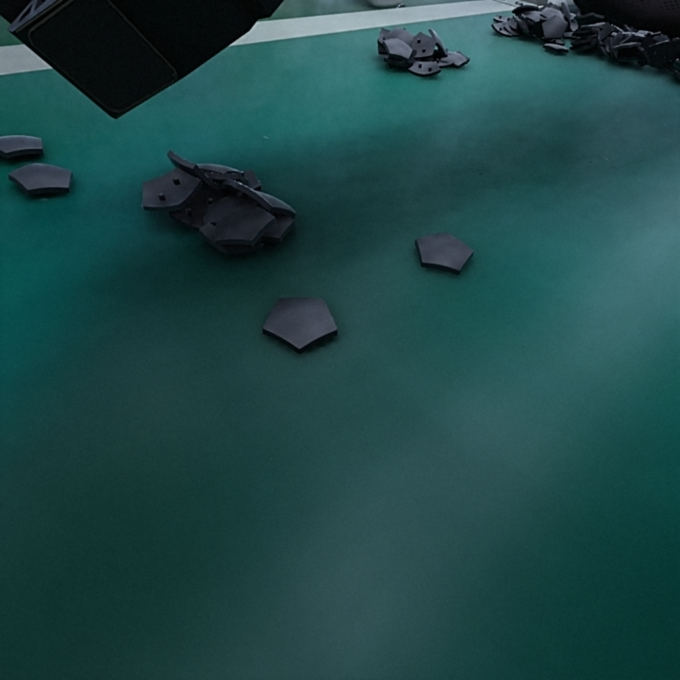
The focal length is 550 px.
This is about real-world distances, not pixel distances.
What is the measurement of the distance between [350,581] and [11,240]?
14.0 centimetres

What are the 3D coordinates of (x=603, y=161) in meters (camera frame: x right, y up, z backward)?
(0.130, 0.088, -0.270)

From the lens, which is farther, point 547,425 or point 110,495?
point 547,425

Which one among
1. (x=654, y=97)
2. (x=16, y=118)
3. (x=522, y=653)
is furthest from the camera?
(x=654, y=97)

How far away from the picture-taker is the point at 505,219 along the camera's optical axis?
0.211 m

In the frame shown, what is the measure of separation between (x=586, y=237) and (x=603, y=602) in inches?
5.71

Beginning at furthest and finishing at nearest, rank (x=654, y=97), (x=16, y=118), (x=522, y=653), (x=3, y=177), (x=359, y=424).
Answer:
(x=654, y=97) > (x=16, y=118) > (x=3, y=177) > (x=359, y=424) > (x=522, y=653)

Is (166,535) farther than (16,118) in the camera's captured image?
No

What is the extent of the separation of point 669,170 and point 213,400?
25.9cm

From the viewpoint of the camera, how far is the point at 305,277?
16.7cm

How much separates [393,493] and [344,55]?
12.77 inches

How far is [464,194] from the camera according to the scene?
0.731 feet

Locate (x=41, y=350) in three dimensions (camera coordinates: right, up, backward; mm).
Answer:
(-72, -2, -132)

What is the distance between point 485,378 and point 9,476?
110 mm

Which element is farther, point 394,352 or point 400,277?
point 400,277

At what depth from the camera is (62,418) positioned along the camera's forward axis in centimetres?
11.8

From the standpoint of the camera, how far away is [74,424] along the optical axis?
117mm

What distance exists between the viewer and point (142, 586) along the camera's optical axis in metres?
0.094

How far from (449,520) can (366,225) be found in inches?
4.54

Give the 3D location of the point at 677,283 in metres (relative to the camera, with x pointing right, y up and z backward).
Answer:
(0.117, 0.020, -0.190)

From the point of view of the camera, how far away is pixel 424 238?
184 millimetres

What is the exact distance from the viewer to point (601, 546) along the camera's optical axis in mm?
110

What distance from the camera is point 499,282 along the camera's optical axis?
0.178 metres
